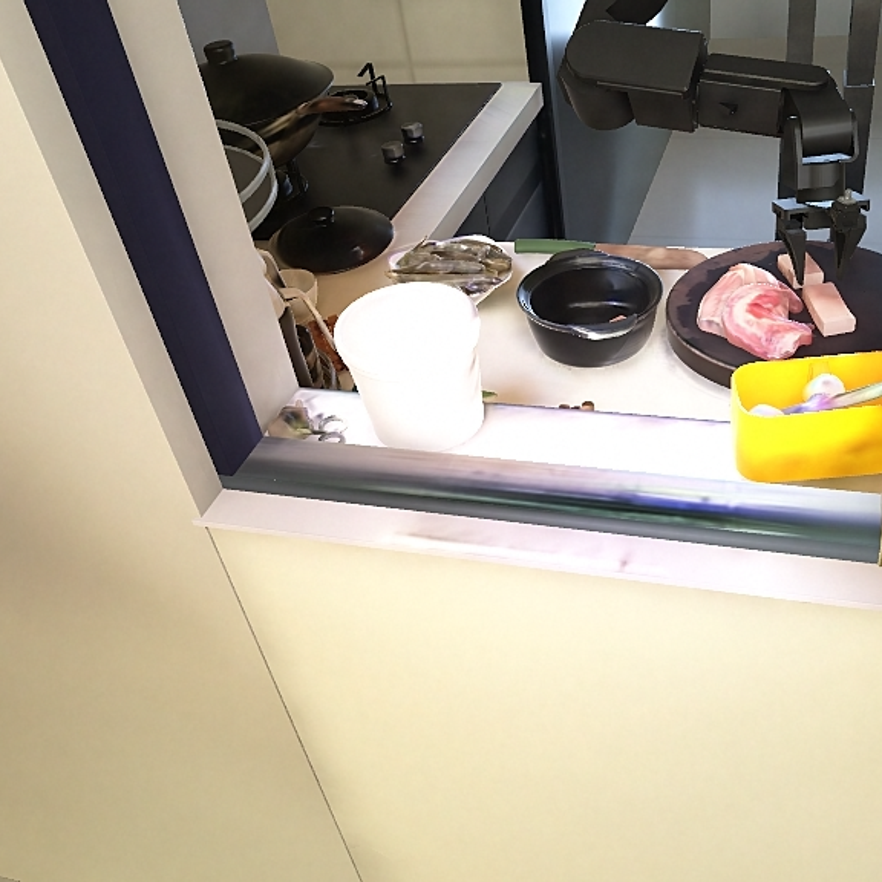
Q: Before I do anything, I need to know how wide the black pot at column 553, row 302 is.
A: Something like 0.18 metres.
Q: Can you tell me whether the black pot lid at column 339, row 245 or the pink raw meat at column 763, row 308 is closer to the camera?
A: The pink raw meat is the nearer one.
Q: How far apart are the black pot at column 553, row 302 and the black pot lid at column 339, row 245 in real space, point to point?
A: Estimated: 0.41 metres.
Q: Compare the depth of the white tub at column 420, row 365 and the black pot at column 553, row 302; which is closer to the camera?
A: I'd say the white tub.
